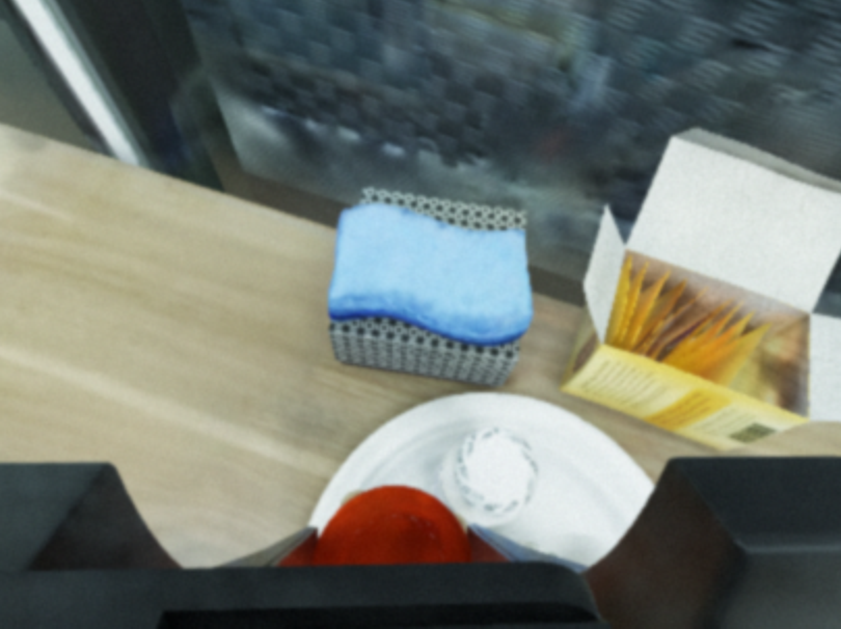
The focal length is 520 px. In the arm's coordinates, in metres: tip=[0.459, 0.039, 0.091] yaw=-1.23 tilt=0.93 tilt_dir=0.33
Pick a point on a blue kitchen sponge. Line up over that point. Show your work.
Blue kitchen sponge: at (457, 266)
Where the gripper would land: (388, 540)
Gap right in the picture: about 0.037 m
Gap up in the picture: about 0.142 m
Picture right, in the arm's axes = (cos(yaw), sin(yaw)) = (cos(-1.23), sin(-1.23)) = (0.334, -0.942)
Picture up, in the arm's axes = (-sin(yaw), cos(yaw)) = (0.942, 0.334)
Move = gap right * picture right + gap up * picture up = 0.037 * (0.334, -0.942) + 0.142 * (0.942, 0.334) = (0.146, 0.013) m
New position = tip + move = (0.459, 0.039) + (0.146, 0.013) = (0.605, 0.052) m
Length of the move = sqrt(0.146^2 + 0.013^2) = 0.147 m
Lined up before the move (within 0.02 m)? 0.147 >= 0.02, so no
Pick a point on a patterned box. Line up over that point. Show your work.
Patterned box: at (374, 335)
Where the gripper would land: (388, 540)
Gap right in the picture: about -0.009 m
Gap up in the picture: about 0.109 m
Picture right, in the arm's axes = (cos(yaw), sin(yaw)) = (cos(-1.23), sin(-1.23)) = (0.334, -0.942)
Picture up, in the arm's axes = (-sin(yaw), cos(yaw)) = (0.942, 0.334)
Move = gap right * picture right + gap up * picture up = -0.009 * (0.334, -0.942) + 0.109 * (0.942, 0.334) = (0.100, 0.045) m
New position = tip + move = (0.459, 0.039) + (0.100, 0.045) = (0.559, 0.084) m
Length of the move = sqrt(0.100^2 + 0.045^2) = 0.110 m
Lined up before the move (within 0.02 m)? 0.110 >= 0.02, so no
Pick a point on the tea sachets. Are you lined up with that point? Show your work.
Tea sachets: at (702, 356)
Where the gripper would land: (388, 540)
Gap right in the picture: about 0.181 m
Gap up in the picture: about 0.097 m
Picture right, in the arm's axes = (cos(yaw), sin(yaw)) = (cos(-1.23), sin(-1.23)) = (0.334, -0.942)
Picture up, in the arm's axes = (-sin(yaw), cos(yaw)) = (0.942, 0.334)
Move = gap right * picture right + gap up * picture up = 0.181 * (0.334, -0.942) + 0.097 * (0.942, 0.334) = (0.152, -0.138) m
New position = tip + move = (0.459, 0.039) + (0.152, -0.138) = (0.611, -0.099) m
Length of the move = sqrt(0.152^2 + (-0.138)^2) = 0.205 m
Lined up (within 0.02 m)? 0.205 >= 0.02, so no
